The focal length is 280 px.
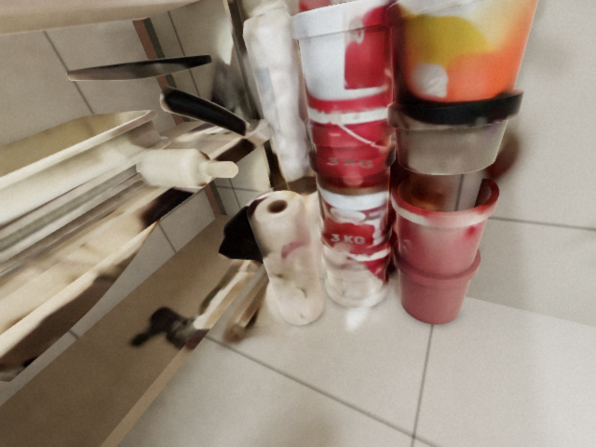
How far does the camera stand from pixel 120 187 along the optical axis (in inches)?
17.20

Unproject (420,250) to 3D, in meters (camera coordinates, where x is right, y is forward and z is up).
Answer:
(0.254, 0.574, -0.055)

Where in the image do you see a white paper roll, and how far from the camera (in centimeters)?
(289, 249), 61.3 centimeters

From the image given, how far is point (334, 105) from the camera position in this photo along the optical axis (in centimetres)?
48.6

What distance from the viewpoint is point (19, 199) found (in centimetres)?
34.6

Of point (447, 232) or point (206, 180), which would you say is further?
point (447, 232)

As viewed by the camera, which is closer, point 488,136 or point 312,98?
point 488,136

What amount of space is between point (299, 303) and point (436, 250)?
0.35 meters

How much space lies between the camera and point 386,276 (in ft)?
2.67

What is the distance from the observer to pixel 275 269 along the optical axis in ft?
2.15

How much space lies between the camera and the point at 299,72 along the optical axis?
1.906ft

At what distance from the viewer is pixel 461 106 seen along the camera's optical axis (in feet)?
1.22

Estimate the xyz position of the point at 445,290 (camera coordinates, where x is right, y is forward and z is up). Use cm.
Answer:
(32.7, 61.3, -14.8)

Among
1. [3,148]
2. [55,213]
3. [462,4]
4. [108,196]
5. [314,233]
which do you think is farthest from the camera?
[314,233]

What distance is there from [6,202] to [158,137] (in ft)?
0.75

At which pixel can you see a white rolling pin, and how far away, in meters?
(185, 161), 0.413 meters

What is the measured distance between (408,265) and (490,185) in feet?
0.75

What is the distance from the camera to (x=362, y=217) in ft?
2.01

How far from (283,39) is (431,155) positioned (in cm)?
36.3
